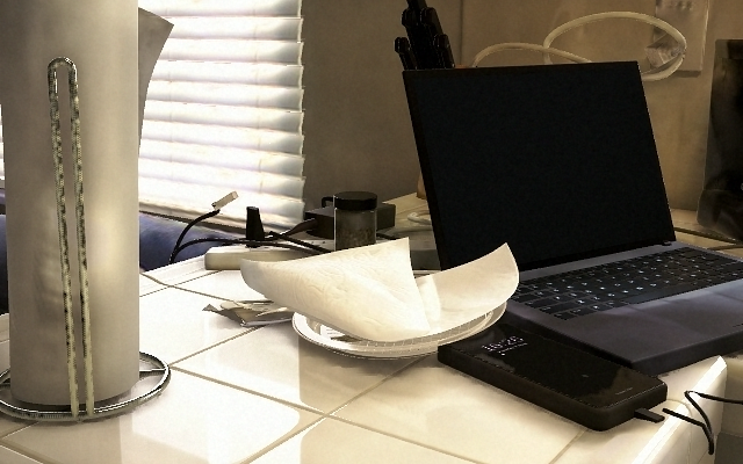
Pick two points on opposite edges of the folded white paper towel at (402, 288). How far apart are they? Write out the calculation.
Real size ≈ 20.5 cm
Edge pixels: (278, 304), (518, 274)
Apparent size = √((518 − 278)² + (304 − 274)²) = 242 px
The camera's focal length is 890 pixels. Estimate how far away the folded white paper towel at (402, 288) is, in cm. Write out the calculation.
Distance = focal length × real size ÷ apparent size = 890 × 20.5 ÷ 242 = 75.4 cm
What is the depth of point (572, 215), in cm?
94.0
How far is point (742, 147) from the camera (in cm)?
113.9
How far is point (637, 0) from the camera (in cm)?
128.0
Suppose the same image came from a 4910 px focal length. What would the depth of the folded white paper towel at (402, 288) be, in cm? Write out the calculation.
Distance = focal length × real size ÷ apparent size = 4910 × 20.5 ÷ 242 = 415.9 cm
